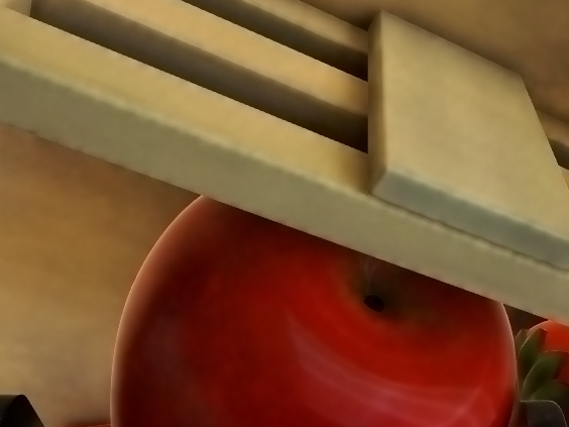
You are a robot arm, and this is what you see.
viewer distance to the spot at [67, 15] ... 8.2 cm
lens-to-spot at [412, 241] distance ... 7.7 cm
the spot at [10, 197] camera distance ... 15.3 cm
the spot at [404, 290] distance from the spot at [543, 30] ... 5.4 cm
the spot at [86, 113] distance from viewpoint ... 6.9 cm
